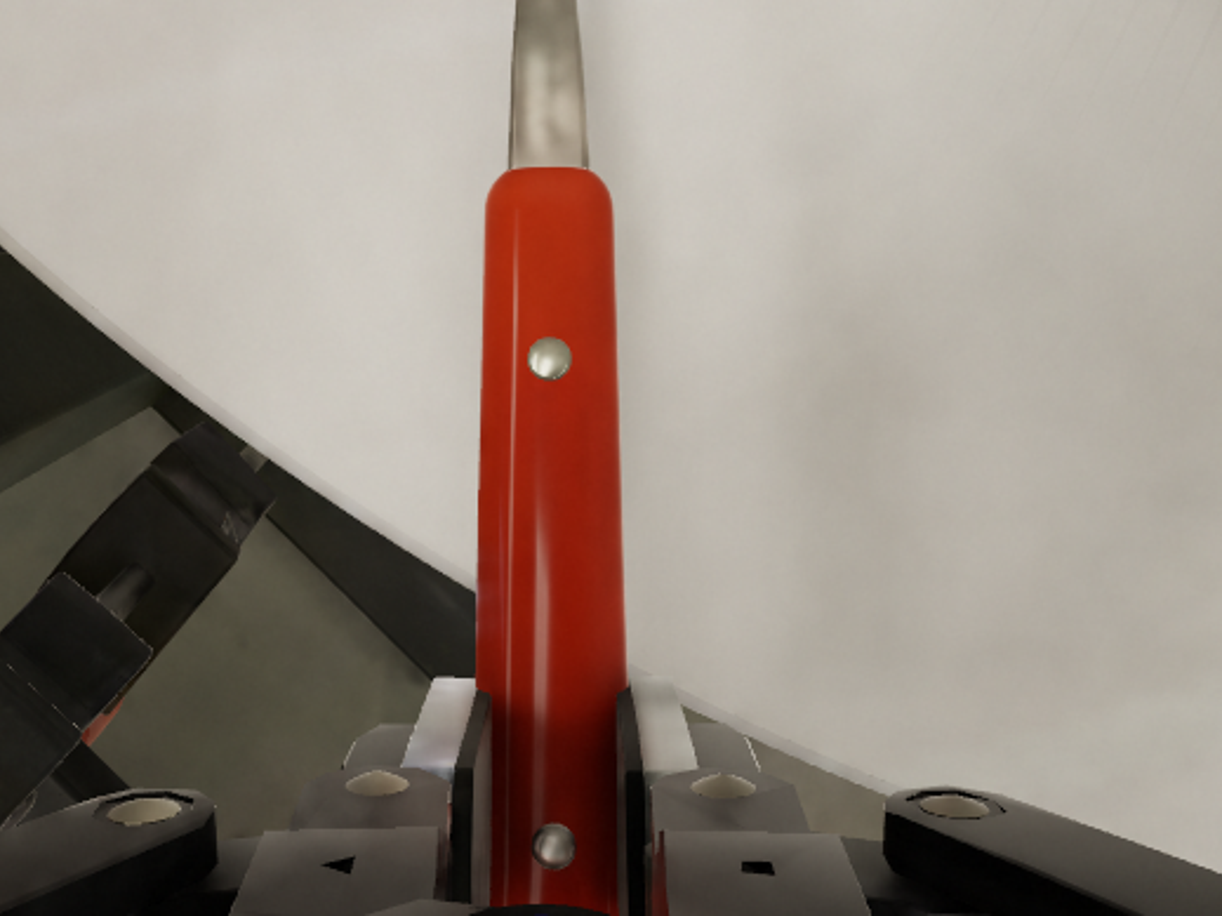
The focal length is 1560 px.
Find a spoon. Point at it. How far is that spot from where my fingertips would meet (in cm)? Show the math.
Where the fingertips would meet: pixel (554, 762), depth ≈ 17.4 cm
Spoon: pixel (563, 309), depth ≈ 16.6 cm
Ahead = object depth - fingertip depth = 16.6 - 17.4 = -0.8 cm
Right of the fingertips ≈ 0.1 cm
Down from the fingertips ≈ -5.0 cm
Total distance = √(ahead² + right² + down²) = √((-0.8)² + 0.1² + (-5.0)²) = 5.1 cm
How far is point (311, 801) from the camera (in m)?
0.126
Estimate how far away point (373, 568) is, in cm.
92.6
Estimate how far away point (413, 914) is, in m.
0.041
